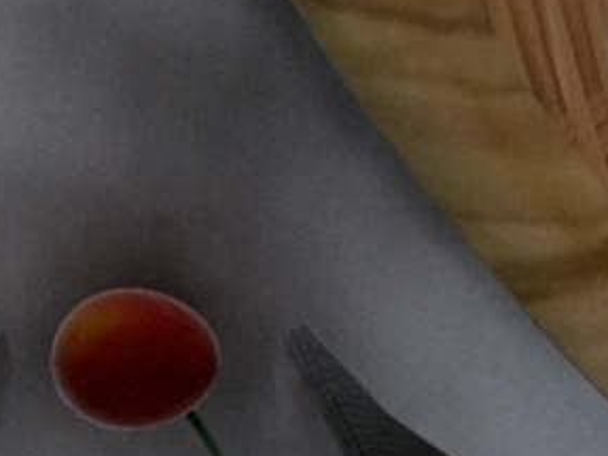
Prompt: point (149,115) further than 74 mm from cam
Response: yes

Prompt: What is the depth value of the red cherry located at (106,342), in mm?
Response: 139 mm

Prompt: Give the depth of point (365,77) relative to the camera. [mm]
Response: 109 mm

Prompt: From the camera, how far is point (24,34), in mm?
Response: 137 mm

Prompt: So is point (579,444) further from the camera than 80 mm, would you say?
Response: yes

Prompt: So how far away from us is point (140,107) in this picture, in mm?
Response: 144 mm

